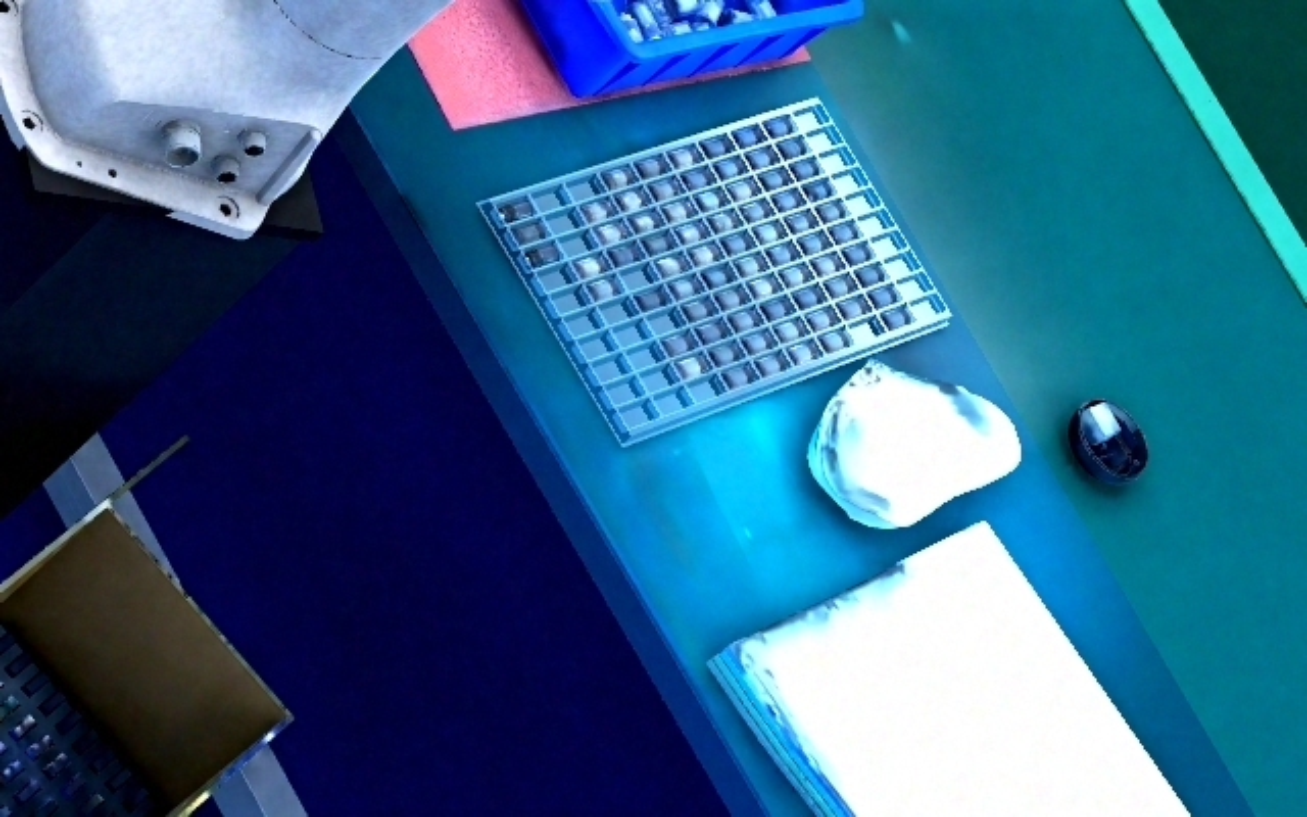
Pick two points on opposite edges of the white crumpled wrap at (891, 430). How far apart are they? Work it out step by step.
Actual size ≈ 10.1 cm
Edge pixels: (845, 383), (957, 496)
Size in the image = √((957 - 845)² + (496 - 383)²) = 159 px
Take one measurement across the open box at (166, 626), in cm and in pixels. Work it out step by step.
Actual size ≈ 18.6 cm
Edge pixels: (83, 516), (260, 749)
Size in the image = √((260 - 83)² + (749 - 516)²) = 293 px
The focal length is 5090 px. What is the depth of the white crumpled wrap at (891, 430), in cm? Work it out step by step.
Depth = focal length × actual size / size in the image = 5090 × 10.1 / 159 = 323.3 cm
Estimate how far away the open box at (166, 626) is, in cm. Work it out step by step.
Depth = focal length × actual size / size in the image = 5090 × 18.6 / 293 = 323.1 cm
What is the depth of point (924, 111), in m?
3.46
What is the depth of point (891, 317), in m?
3.31
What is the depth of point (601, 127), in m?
3.25
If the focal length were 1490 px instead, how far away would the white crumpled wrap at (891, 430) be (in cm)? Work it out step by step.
Depth = focal length × actual size / size in the image = 1490 × 10.1 / 159 = 94.6 cm
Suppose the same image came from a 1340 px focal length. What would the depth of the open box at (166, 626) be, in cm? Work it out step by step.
Depth = focal length × actual size / size in the image = 1340 × 18.6 / 293 = 85.1 cm
